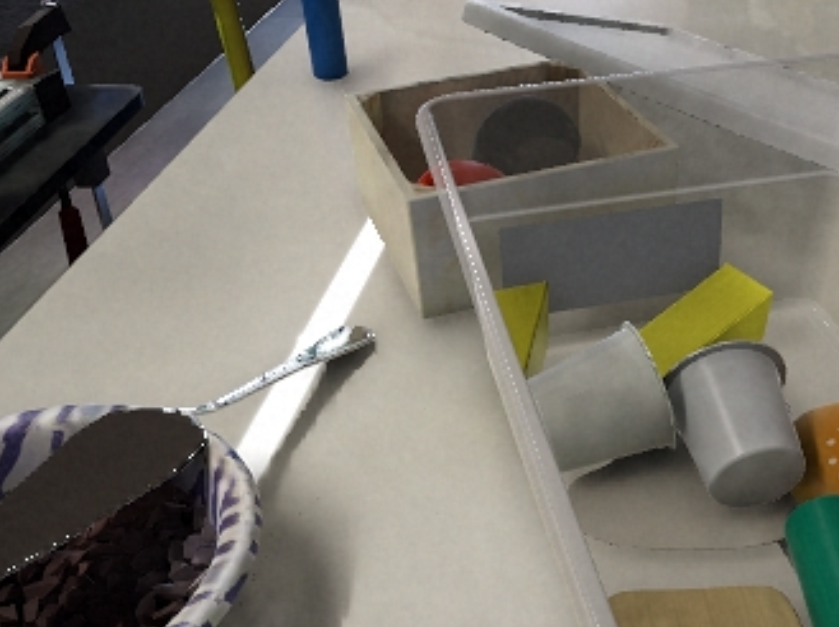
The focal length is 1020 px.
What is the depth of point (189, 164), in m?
0.625
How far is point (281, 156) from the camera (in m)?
0.631
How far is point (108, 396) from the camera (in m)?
0.440
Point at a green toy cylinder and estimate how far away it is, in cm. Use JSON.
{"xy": [832, 592], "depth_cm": 30.7}
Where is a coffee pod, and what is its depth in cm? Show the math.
Location: (707, 383)
Edge pixels: (715, 344), (762, 504)
Apparent size = √((762 − 715)² + (504 − 344)²) = 167 px
True size ≈ 5.9 cm
Distance = focal length × true size / apparent size = 1020 × 5.9 / 167 = 36.0 cm
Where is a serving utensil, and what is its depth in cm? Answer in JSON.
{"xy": [98, 467], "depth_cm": 33.9}
